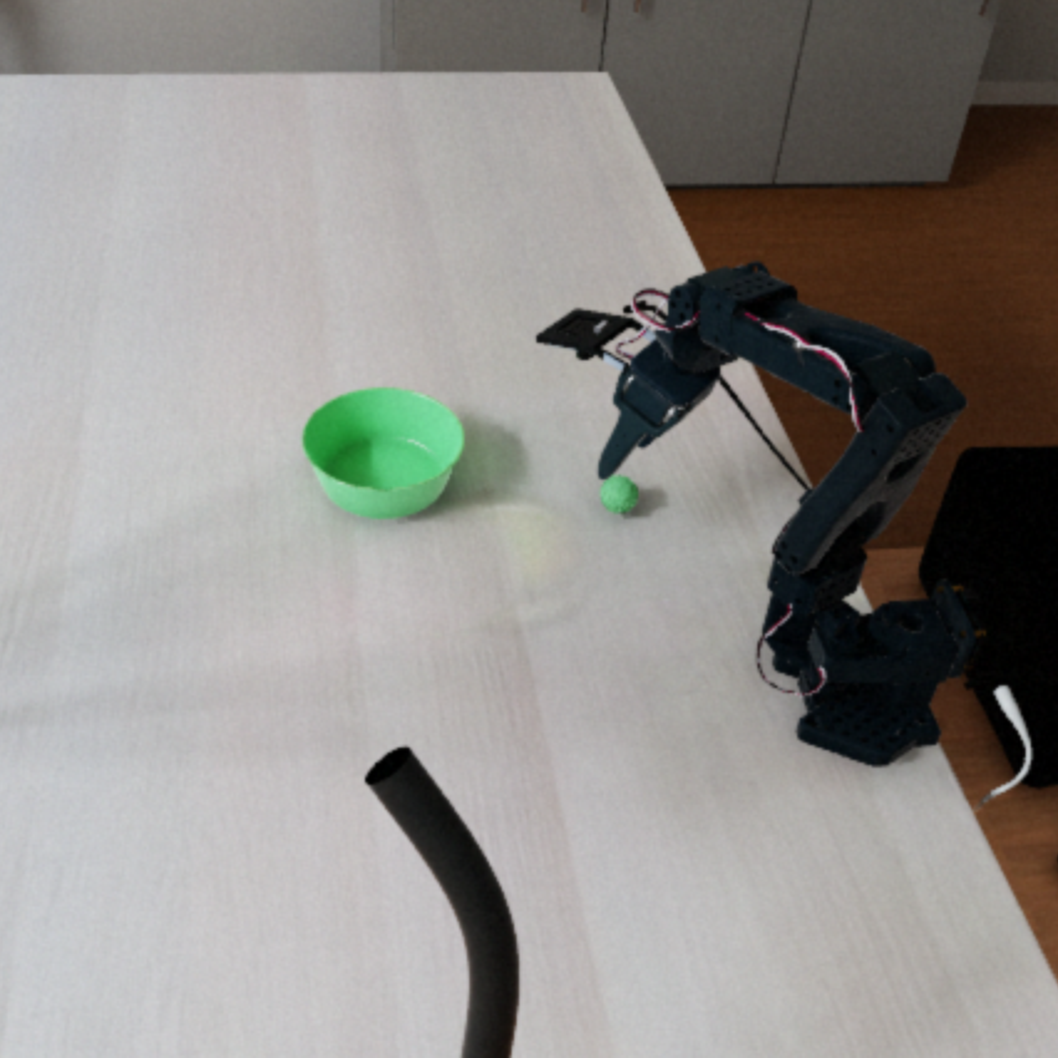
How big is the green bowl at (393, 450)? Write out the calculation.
True size ≈ 11.0 cm
Edge pixels: (306, 453), (461, 453)
Size in the image = 461 - 306 = 155 px
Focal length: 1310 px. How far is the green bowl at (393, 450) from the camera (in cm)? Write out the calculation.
Depth = focal length × true size / size in the image = 1310 × 11.0 / 155 = 93.0 cm
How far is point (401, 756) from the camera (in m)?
0.43
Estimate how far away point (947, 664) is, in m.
0.80
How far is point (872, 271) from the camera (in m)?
2.63
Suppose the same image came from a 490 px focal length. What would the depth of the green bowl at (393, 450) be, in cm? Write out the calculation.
Depth = focal length × true size / size in the image = 490 × 11.0 / 155 = 34.8 cm
